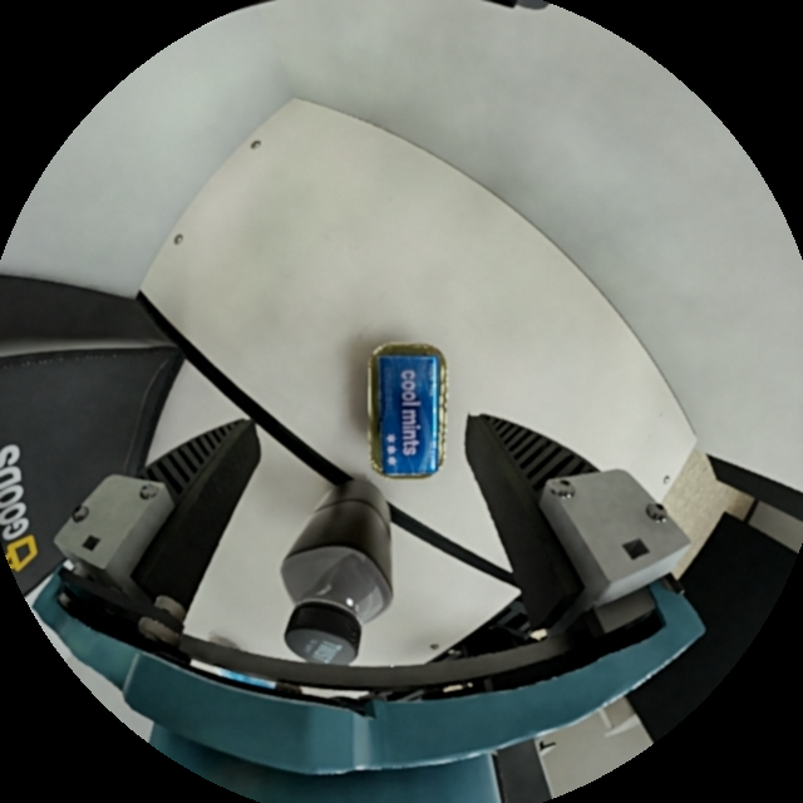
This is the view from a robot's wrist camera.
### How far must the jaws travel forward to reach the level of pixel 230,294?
159 mm from the fingertips.

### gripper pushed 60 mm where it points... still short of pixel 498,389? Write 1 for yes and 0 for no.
1

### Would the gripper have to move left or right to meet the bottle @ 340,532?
Looks like left.

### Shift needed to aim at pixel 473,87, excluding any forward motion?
Move 75 mm to the right and 223 mm up to align with pixel 473,87.

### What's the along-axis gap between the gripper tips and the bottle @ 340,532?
7 mm more.

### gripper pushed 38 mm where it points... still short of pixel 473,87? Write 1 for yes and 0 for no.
1

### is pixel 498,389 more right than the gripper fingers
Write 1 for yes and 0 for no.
1

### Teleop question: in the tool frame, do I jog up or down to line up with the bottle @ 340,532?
For pointing at the bottle @ 340,532, the required vertical shift in the gripper's frame is down.

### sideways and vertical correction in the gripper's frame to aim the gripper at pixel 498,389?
The in-plane displacement from the gripper axis to pixel 498,389 amounts to 114 mm to the right and 26 mm down.

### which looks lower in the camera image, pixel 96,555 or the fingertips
In the camera image, pixel 96,555 appears lower than the fingertips.

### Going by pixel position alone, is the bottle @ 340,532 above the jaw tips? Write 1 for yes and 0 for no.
0.

